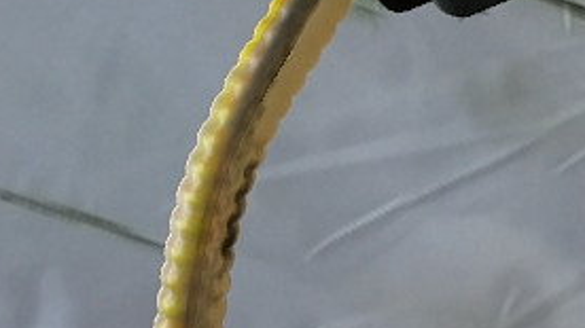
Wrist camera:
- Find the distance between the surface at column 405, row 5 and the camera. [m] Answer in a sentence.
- The surface at column 405, row 5 sits 0.150 metres from the camera.
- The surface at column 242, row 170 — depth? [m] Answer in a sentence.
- In this image, the depth of the surface at column 242, row 170 is roughly 0.138 metres.
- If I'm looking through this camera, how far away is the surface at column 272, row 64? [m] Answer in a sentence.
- From the lens, the surface at column 272, row 64 is about 0.136 metres away.
